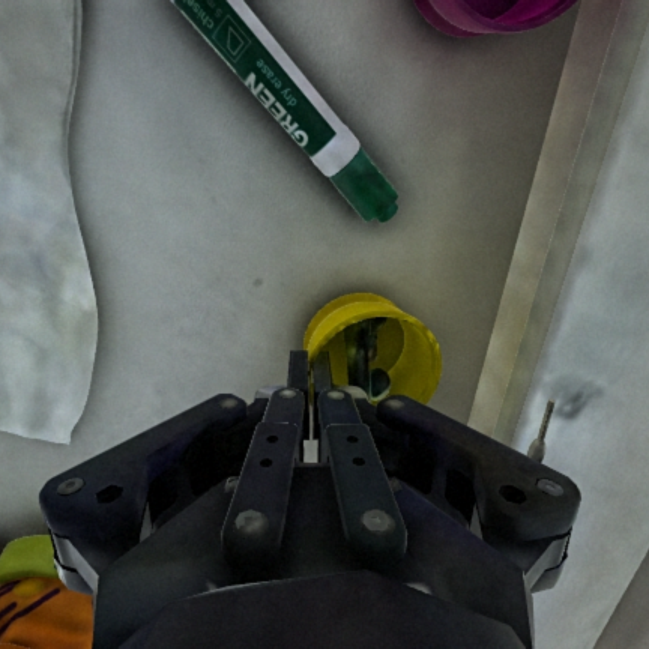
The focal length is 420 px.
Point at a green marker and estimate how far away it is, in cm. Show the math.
Location: (316, 129)
Edge pixels: (250, 90), (288, 57)
Size in pixels = sqrt((288 - 250)^2 + (90 - 57)^2) = 50 px
Actual size ≈ 1.7 cm
Distance = focal length * actual size / size in pixels = 420 * 1.7 / 50 = 14.3 cm
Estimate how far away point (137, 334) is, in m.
0.192
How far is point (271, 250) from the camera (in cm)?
18.5
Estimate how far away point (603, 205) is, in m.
0.118
